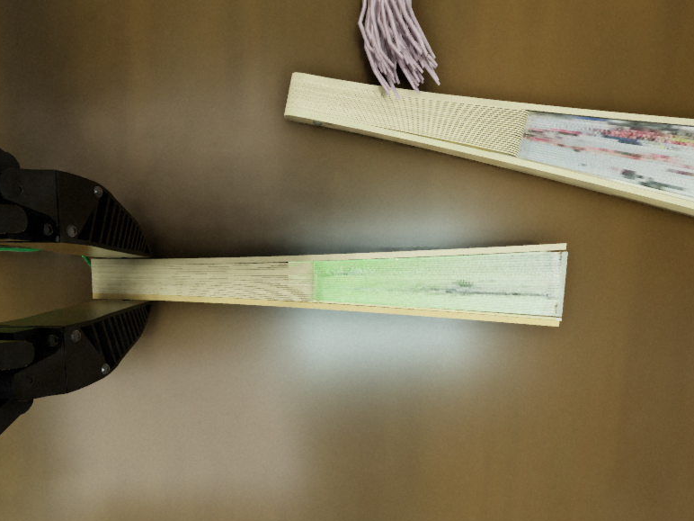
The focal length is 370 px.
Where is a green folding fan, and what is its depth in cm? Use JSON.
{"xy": [361, 287], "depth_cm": 16.2}
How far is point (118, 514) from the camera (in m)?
0.20
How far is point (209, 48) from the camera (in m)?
0.18
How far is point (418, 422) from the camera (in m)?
0.18
